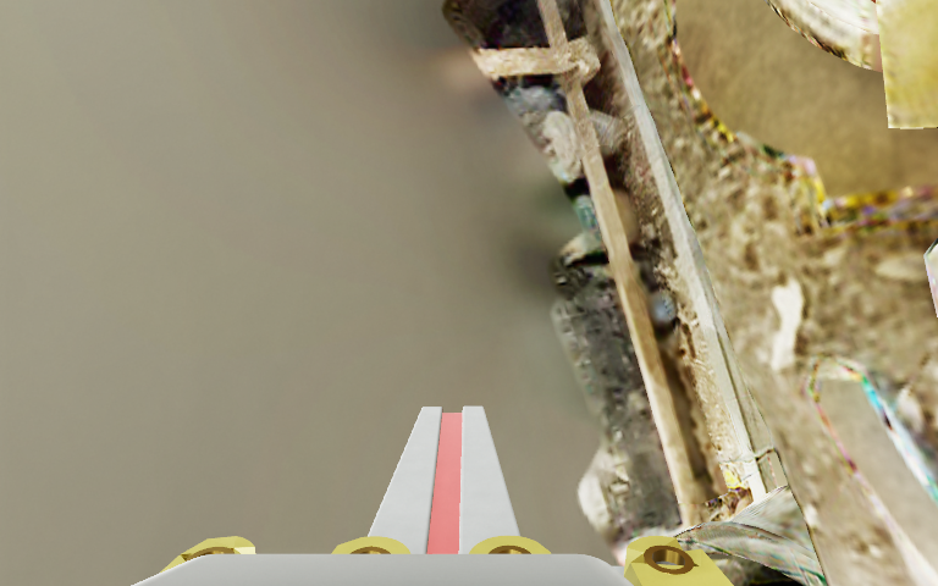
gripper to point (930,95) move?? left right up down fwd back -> 106mm right, 81mm up and 13mm forward
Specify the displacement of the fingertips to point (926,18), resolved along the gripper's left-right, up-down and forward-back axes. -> 102mm right, 96mm up and 12mm forward
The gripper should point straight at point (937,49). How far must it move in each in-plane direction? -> 104mm right and 90mm up
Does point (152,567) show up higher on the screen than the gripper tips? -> no
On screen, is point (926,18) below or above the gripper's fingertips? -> above
